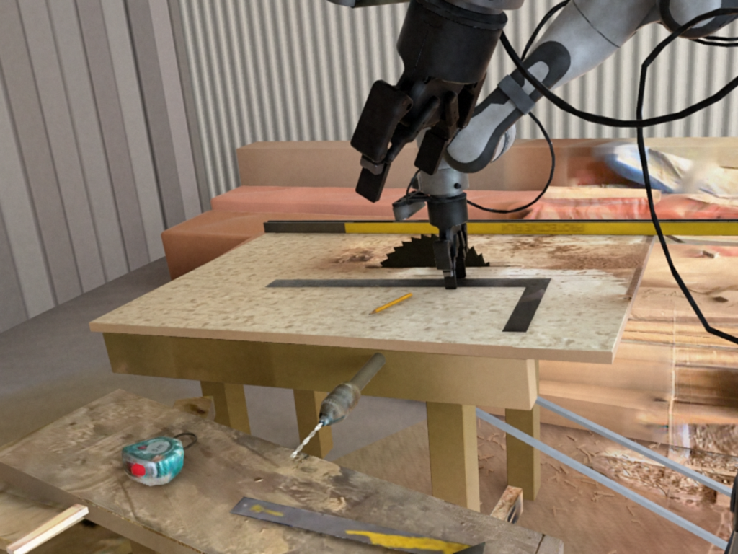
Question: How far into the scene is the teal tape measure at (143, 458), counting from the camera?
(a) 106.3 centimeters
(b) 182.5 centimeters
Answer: a

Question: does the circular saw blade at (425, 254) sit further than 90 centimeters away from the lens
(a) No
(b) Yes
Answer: b

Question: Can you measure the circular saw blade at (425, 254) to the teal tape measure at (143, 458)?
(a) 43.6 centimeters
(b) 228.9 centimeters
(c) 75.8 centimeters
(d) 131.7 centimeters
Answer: c

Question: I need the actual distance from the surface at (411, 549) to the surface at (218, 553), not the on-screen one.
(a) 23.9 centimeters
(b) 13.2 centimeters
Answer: a

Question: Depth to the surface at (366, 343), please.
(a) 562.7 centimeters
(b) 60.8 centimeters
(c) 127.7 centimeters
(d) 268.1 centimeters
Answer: c

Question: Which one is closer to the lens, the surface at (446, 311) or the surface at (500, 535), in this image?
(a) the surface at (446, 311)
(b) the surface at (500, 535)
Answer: b

